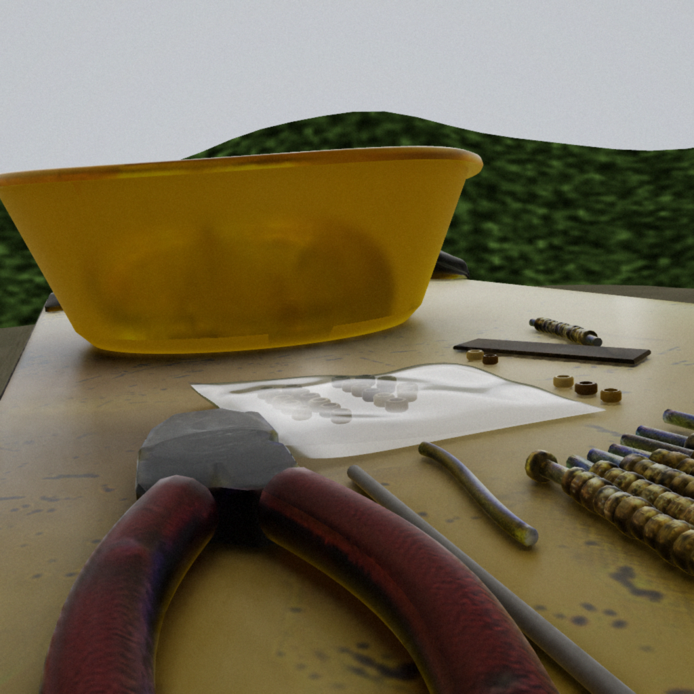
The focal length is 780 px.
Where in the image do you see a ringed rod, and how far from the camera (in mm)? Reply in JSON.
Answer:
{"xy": [652, 526], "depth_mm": 128}

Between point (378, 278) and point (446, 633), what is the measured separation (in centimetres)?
29.2

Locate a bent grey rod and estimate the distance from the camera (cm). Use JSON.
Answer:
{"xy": [488, 504], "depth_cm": 14.7}

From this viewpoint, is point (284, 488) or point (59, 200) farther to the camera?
point (59, 200)

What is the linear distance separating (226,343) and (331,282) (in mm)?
57

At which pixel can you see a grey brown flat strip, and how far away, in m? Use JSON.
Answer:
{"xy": [629, 358], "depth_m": 0.278}

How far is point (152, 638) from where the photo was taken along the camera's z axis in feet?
0.315

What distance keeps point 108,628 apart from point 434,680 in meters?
0.038

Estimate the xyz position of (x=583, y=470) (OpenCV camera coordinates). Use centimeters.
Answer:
(4.6, 2.4, 15.3)

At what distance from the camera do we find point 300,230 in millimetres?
337

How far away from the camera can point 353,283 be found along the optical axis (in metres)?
0.363

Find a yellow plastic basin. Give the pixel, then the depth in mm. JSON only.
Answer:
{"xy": [314, 224], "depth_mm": 338}

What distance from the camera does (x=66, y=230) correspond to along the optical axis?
34.8 centimetres

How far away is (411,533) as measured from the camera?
0.110 meters

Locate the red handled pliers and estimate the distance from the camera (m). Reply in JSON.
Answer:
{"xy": [120, 614], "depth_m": 0.094}

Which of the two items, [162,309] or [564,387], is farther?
[162,309]

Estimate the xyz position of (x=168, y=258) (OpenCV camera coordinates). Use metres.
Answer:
(-0.077, -0.038, 0.337)

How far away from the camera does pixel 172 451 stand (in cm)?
16.7

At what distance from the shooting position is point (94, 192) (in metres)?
0.328

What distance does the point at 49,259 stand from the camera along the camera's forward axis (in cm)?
37.3

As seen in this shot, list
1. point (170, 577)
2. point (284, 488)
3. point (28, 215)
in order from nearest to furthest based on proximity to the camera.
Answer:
point (170, 577) < point (284, 488) < point (28, 215)
